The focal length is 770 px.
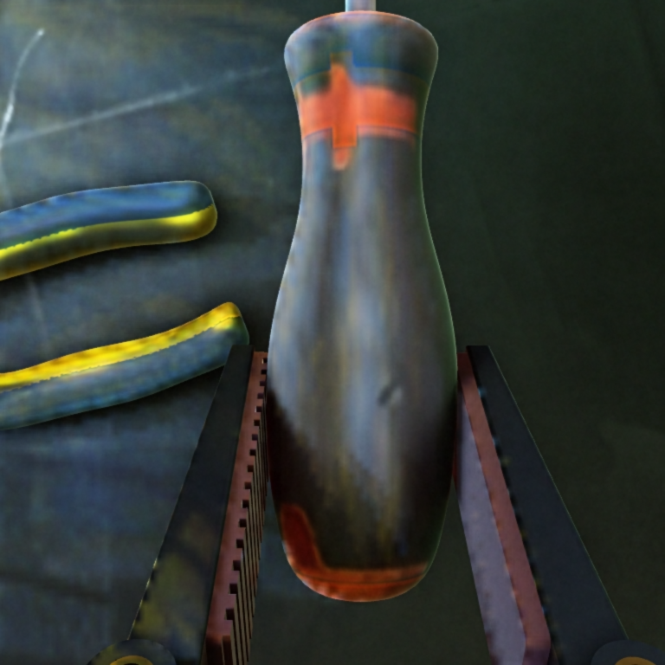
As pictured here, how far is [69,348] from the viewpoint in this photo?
0.213 m

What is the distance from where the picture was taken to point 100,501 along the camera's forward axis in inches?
8.37

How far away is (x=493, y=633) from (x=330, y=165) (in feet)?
0.278

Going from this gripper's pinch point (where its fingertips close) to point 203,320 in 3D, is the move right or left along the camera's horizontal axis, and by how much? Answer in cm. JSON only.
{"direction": "left", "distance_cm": 3.8}

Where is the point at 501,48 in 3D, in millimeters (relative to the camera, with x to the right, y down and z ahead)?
(47, -78, 213)

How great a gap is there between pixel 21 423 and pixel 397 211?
0.117 meters

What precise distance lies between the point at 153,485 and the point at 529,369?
10.8 centimetres

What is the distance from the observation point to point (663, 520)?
21.2cm

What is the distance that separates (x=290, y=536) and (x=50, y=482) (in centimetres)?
9.9

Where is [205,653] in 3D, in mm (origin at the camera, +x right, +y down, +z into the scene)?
(-16, 40, 95)

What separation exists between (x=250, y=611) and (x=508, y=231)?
132 mm

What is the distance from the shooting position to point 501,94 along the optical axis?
0.699 feet

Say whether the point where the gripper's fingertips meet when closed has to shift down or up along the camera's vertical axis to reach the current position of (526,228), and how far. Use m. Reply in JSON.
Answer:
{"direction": "up", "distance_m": 0.042}

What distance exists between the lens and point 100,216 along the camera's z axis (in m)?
0.194

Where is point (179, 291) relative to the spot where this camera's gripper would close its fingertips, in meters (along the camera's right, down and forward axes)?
(-0.048, -0.025, 0.054)

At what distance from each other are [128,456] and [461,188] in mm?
118

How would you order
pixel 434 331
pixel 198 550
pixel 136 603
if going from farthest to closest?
1. pixel 136 603
2. pixel 434 331
3. pixel 198 550

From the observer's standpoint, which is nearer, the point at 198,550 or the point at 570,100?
the point at 198,550

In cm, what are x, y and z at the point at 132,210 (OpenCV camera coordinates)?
(-5.0, -3.1, 19.4)

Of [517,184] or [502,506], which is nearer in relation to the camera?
[502,506]

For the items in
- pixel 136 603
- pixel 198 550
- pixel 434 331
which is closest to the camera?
pixel 198 550

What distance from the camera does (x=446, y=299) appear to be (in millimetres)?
147

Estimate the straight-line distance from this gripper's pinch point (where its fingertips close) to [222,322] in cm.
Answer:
5.2

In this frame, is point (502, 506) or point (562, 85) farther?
point (562, 85)

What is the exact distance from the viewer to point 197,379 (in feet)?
0.698

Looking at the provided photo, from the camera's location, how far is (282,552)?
21.2 centimetres

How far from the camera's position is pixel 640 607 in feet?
0.694
